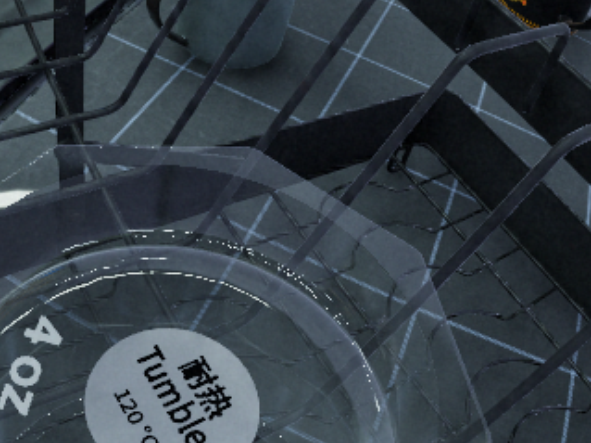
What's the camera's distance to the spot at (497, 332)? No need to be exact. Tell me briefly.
Maybe 39 cm.

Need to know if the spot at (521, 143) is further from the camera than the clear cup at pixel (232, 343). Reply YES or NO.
YES

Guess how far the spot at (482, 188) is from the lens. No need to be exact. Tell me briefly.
Roughly 42 cm.

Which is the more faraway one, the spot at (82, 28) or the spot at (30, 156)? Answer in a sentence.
The spot at (30, 156) sits farther back.

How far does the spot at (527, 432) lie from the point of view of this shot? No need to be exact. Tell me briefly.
35 cm from the camera.

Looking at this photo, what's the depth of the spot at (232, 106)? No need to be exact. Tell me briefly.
47 cm, roughly.

